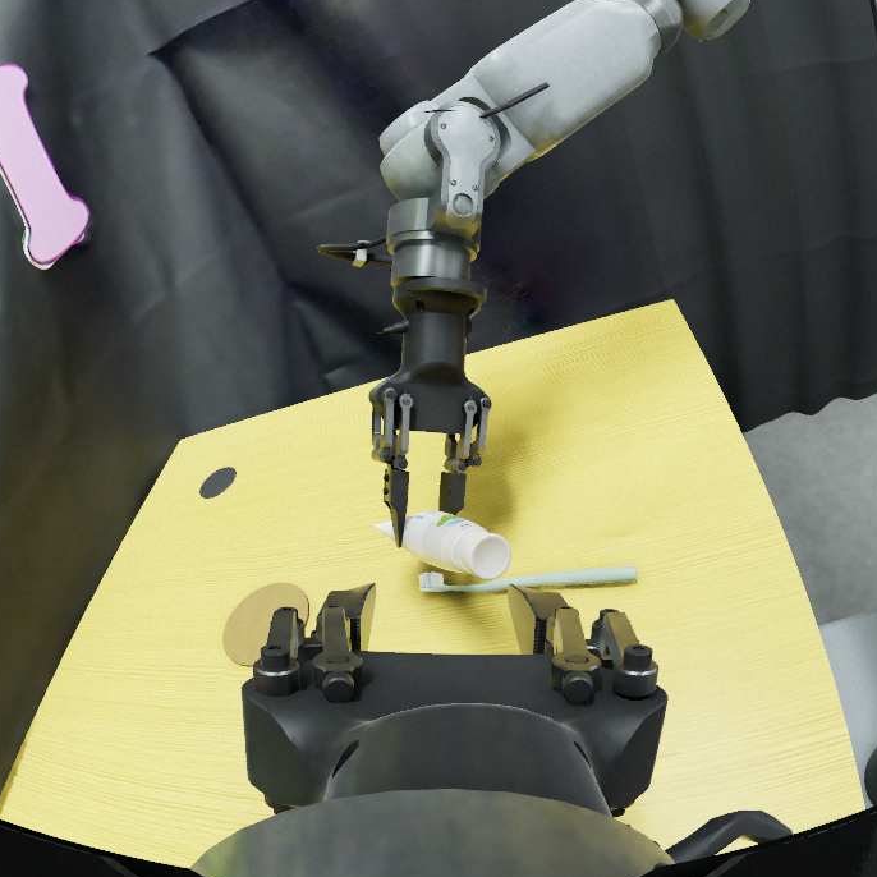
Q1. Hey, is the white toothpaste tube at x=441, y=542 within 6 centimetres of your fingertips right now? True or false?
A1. False

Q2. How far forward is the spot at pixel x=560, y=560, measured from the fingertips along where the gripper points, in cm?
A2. 25.8

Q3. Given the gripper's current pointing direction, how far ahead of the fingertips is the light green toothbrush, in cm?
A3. 21.5

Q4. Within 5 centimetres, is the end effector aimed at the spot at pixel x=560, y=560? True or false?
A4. False

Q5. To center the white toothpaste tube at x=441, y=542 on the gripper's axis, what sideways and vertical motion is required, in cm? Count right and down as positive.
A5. (0.4, 1.4)

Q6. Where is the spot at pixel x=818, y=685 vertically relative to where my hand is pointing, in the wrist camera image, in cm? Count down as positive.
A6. 10.9

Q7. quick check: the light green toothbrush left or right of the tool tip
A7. right

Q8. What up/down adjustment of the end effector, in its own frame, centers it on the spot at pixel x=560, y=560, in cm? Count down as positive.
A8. 5.5

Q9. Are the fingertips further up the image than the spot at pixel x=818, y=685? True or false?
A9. True

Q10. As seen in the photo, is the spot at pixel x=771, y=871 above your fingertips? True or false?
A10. False

